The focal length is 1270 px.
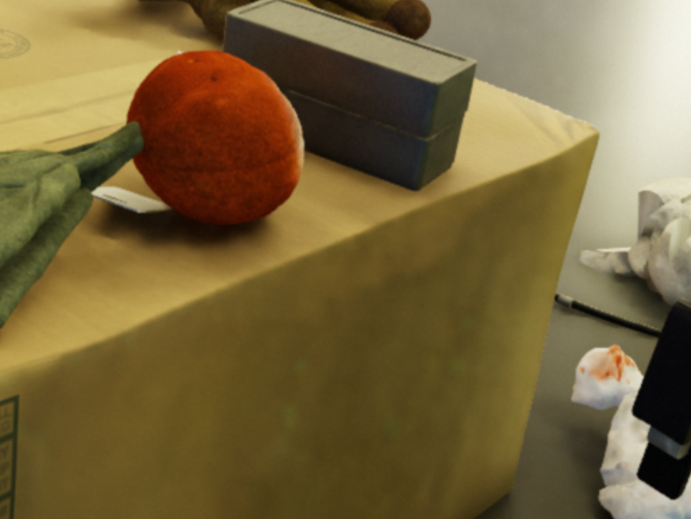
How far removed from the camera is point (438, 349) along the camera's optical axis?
69.3cm

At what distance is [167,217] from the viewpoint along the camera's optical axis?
1.845 ft

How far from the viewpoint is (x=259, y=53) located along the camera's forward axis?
64.8 cm

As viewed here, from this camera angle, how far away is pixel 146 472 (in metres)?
0.524

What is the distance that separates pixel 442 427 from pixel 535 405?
241 millimetres

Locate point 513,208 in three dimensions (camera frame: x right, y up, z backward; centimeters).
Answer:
(9.1, 2.8, -69.2)

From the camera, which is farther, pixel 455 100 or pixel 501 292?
pixel 501 292

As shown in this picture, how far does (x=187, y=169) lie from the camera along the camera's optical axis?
20.50 inches

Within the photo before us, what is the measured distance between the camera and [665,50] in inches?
74.20

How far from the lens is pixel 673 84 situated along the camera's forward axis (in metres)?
1.743

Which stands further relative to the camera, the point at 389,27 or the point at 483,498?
the point at 483,498

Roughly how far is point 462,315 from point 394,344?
2.51 inches

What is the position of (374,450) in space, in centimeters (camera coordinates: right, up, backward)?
(1.6, -10.2, -68.1)

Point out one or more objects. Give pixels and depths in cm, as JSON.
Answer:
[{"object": "dark grey block", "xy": [406, 169], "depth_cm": 62.7}]

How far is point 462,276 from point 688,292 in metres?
0.471

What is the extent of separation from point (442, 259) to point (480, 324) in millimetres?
82

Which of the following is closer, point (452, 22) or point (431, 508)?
point (431, 508)

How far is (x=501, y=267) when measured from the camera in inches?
28.08
